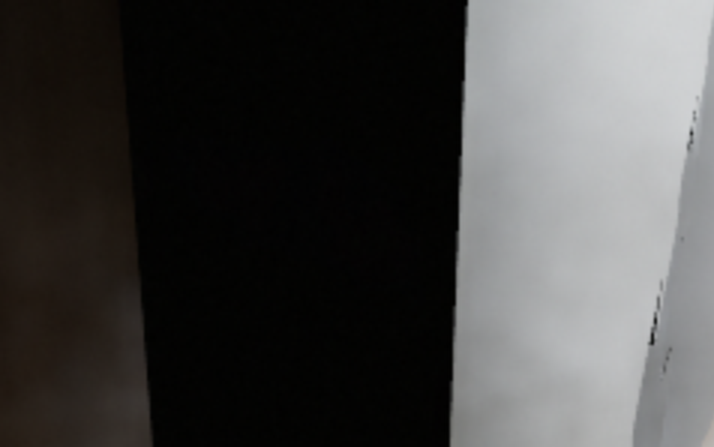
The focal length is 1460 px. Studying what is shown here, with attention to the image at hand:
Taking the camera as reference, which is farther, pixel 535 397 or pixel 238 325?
pixel 535 397

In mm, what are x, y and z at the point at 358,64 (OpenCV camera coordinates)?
(0, -7, 68)

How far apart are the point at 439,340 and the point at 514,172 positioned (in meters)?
0.016

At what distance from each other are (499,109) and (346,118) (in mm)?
12

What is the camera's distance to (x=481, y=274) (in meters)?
0.079

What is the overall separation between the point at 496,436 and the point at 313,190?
0.097 ft

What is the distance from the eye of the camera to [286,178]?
0.236 feet

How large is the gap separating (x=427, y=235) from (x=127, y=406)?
17.7cm

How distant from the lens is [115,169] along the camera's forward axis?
22.2cm

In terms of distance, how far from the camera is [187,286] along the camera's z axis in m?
0.077

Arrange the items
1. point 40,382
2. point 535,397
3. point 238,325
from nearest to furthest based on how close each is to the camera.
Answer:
point 238,325
point 535,397
point 40,382

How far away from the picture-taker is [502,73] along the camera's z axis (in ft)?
0.253

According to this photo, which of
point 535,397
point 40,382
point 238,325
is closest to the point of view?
point 238,325

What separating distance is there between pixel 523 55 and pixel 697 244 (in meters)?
0.556

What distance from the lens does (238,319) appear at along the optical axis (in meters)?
0.077

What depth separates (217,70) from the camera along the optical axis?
0.070 m

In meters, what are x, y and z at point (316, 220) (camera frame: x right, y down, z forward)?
(-0.002, 0.000, 0.073)

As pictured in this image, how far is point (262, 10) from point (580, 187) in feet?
0.209

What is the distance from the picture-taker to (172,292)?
7.7 cm

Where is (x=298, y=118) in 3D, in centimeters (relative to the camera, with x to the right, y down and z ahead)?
(-0.3, -0.5, 7.0)

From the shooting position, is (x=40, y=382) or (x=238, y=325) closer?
(x=238, y=325)

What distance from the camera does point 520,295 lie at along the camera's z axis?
97 millimetres
